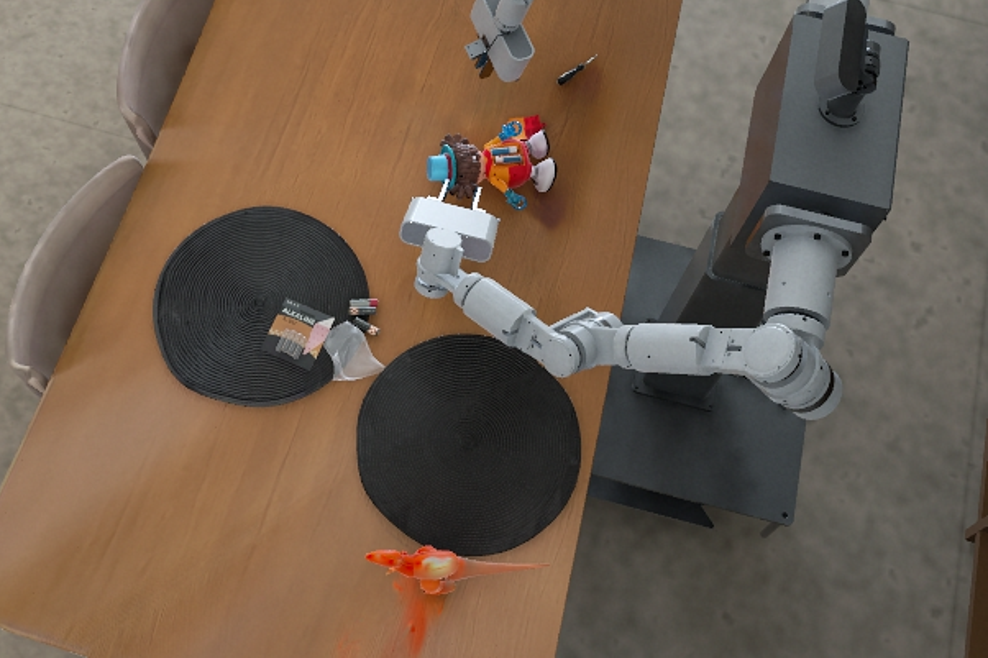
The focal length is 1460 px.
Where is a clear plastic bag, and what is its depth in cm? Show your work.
Position in the image: (342, 338)
Endpoints: (344, 321), (361, 378)
Span in pixels = sqrt((361 - 344)**2 + (378 - 321)**2) = 59 px
Real span ~ 10.9 cm
Depth = focal length * real span / span in pixels = 1460 * 10.9 / 59 = 269.7 cm
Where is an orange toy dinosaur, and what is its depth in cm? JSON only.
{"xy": [432, 565], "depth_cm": 232.8}
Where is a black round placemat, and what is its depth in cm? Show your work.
Position in the image: (491, 475)
Endpoints: (387, 365), (547, 525)
Span in pixels = sqrt((547 - 387)**2 + (525 - 365)**2) = 226 px
Real span ~ 39.1 cm
Depth = focal length * real span / span in pixels = 1460 * 39.1 / 226 = 252.6 cm
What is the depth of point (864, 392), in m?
3.447
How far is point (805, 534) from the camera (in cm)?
329.0
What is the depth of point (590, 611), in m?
3.201
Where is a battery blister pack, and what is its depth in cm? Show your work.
Position in the image: (301, 333)
Endpoints: (285, 359), (310, 307)
Span in pixels = sqrt((310 - 285)**2 + (359 - 307)**2) = 58 px
Real span ~ 10.5 cm
Depth = focal length * real span / span in pixels = 1460 * 10.5 / 58 = 264.3 cm
